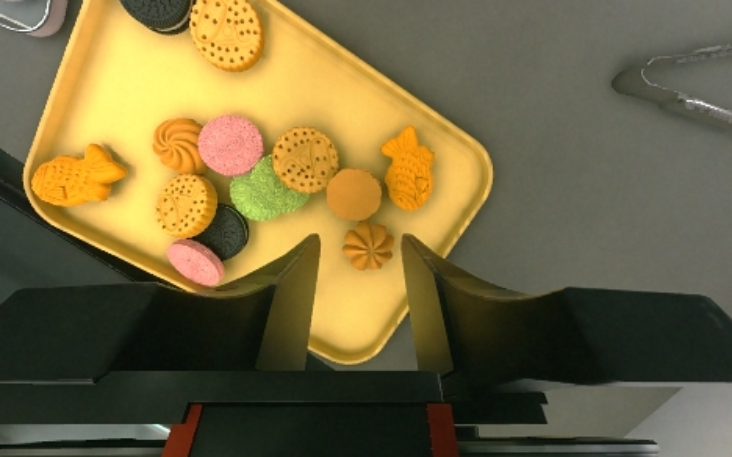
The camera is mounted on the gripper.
[request] Work out how far the orange fish shaped cookie @ (85, 176) is from the camera's viewpoint.
[reply] 187 mm
[request] Work out how far the orange scalloped cookie @ (365, 248) is from the camera's viewpoint.
[reply] 212 mm
[request] Work out how far the surface at (238, 58) is from the camera's viewpoint.
[reply] 181 mm
